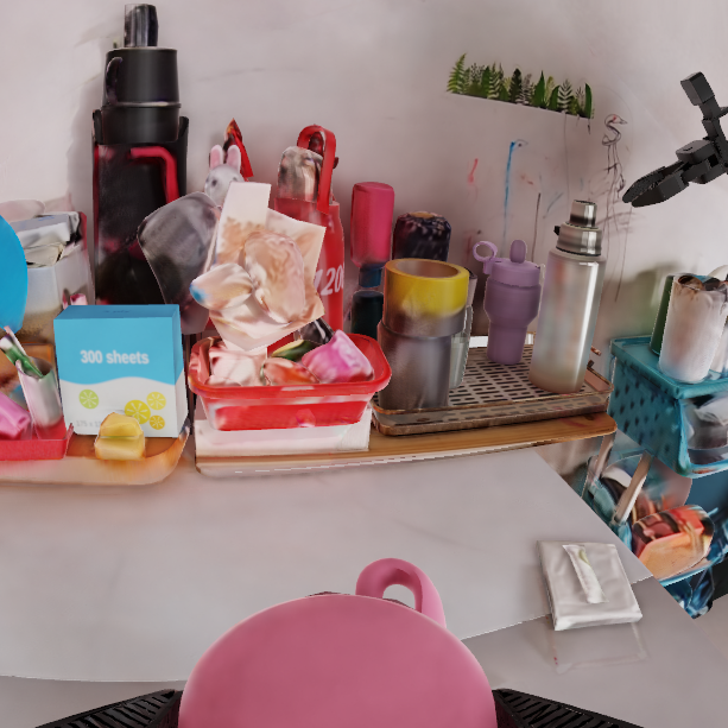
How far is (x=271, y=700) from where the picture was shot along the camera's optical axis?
9.7 cm

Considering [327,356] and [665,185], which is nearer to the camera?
[327,356]

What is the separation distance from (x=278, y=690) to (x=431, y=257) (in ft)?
2.298

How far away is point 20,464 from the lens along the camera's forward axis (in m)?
0.501

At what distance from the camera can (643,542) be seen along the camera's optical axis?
0.950 meters

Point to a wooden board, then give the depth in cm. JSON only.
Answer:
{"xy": [464, 442], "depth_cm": 68.1}

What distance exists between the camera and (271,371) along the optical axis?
0.552 m

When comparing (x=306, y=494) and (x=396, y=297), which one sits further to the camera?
(x=396, y=297)

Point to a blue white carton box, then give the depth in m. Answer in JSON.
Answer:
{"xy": [146, 369], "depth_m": 0.542}

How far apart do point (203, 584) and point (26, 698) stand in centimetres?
18.7

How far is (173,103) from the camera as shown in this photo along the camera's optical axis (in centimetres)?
60.8

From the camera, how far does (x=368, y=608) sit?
12.3 cm

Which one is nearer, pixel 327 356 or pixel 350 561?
pixel 350 561

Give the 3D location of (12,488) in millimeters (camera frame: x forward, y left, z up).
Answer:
(519, 390, -151)

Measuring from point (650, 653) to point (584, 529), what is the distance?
173mm

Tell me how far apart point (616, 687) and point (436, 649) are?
14.22 inches

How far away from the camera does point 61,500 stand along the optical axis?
0.518 metres

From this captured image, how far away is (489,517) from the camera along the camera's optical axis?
0.558 metres

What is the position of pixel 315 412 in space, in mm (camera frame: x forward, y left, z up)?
(570, 50, -51)

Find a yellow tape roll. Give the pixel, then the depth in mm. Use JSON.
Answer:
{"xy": [419, 296], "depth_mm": 622}
